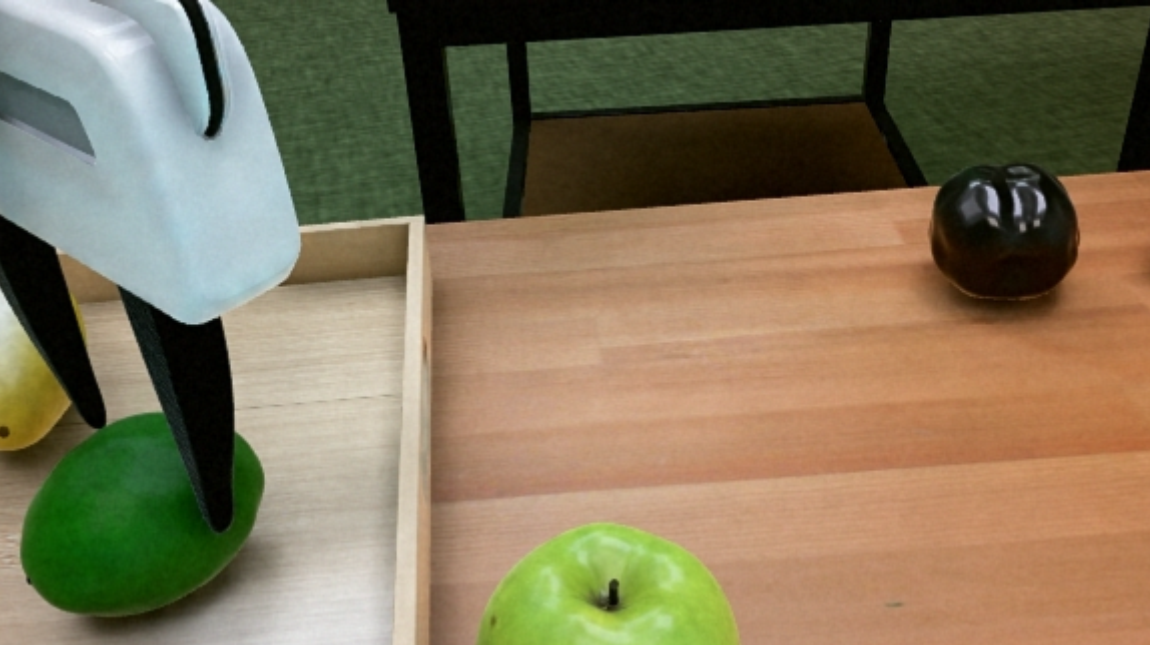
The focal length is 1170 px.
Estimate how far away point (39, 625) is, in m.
0.415
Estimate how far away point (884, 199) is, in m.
0.656
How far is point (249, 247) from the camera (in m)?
0.287
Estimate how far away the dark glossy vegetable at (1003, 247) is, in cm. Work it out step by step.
Physical size ~ 6.3 cm
Edges: (1003, 164), (1003, 298)
Size in the image = 298 - 164 = 134 px
Depth = focal length * physical size / size in the image = 1170 * 6.3 / 134 = 55.0 cm
